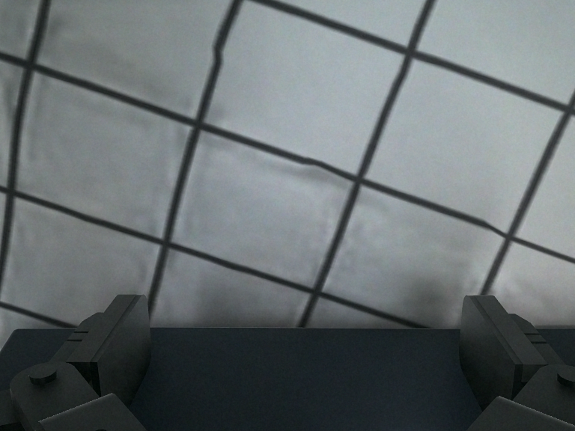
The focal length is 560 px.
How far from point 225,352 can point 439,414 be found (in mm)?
60

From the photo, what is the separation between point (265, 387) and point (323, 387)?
15 millimetres

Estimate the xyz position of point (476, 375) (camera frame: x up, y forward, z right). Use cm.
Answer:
(-4.0, 13.8, 4.7)

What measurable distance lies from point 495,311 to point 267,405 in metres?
0.061

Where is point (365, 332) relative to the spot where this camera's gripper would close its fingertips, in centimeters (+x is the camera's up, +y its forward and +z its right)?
(-0.6, 0.9, 1.9)

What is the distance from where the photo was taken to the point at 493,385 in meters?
0.126

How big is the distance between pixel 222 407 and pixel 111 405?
0.052 meters

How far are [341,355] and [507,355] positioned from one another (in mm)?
53

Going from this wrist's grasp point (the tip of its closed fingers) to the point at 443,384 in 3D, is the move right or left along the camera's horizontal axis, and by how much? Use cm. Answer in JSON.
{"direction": "right", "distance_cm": 3.7}

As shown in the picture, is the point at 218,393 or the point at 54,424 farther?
the point at 218,393

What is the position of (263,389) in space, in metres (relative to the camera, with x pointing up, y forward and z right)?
(-0.045, 0.145, -0.006)

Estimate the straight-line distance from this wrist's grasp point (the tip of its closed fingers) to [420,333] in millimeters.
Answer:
37

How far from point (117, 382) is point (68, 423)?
0.136ft

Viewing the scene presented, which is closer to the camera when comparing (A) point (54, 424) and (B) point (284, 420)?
(A) point (54, 424)

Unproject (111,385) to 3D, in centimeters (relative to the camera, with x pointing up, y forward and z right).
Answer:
(-3.8, 12.4, -3.9)

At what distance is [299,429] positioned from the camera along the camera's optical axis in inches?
5.21

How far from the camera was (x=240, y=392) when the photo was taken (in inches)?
5.65

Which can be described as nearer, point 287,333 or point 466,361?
point 466,361

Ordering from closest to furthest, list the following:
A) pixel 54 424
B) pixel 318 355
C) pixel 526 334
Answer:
1. pixel 54 424
2. pixel 526 334
3. pixel 318 355

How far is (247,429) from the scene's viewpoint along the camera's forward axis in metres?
0.132

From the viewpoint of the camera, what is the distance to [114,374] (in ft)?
0.412

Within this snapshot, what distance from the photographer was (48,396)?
0.102 m

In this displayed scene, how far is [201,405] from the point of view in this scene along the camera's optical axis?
0.457 feet

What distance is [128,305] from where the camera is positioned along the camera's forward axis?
0.141 m

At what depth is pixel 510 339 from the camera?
0.401 ft

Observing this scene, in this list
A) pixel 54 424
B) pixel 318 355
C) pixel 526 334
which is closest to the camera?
pixel 54 424
